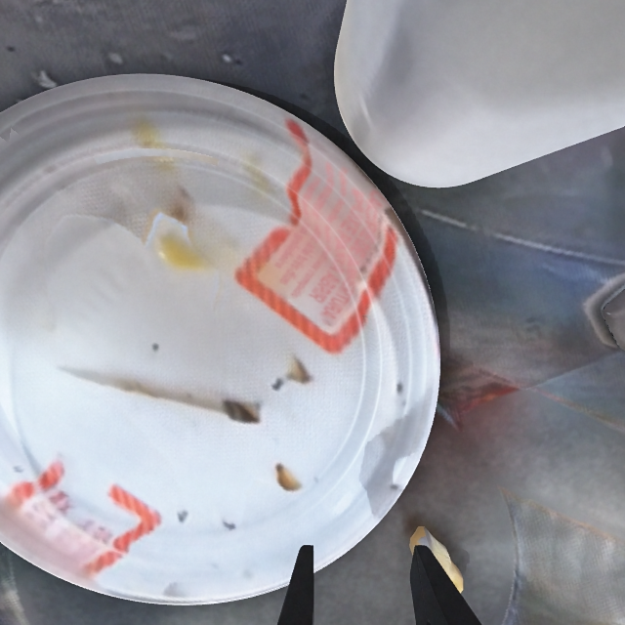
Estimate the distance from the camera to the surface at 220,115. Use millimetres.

115 mm

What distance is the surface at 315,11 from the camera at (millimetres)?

121 mm

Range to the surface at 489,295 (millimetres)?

137 mm

